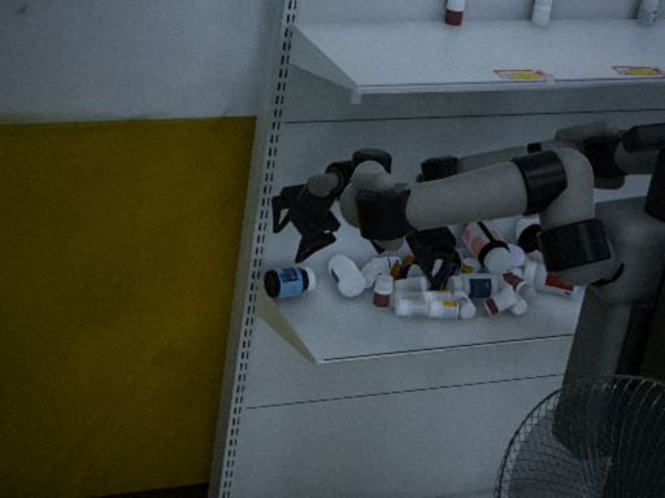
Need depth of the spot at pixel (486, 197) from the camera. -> Measured from the camera, the spot at pixel (486, 197) is 2.36 m away.
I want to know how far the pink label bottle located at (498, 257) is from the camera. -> Looking through the camera, the pink label bottle located at (498, 257) is about 3.09 m away.
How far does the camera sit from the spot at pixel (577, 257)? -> The distance from the camera to the spot at pixel (577, 257) is 2.36 m.
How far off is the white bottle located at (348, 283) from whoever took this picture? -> The white bottle located at (348, 283) is at a depth of 3.03 m.
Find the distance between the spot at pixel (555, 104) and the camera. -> The depth of the spot at pixel (555, 104) is 3.13 m.
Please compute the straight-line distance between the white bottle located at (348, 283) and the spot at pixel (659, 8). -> The white bottle located at (348, 283) and the spot at pixel (659, 8) sit about 0.78 m from each other.
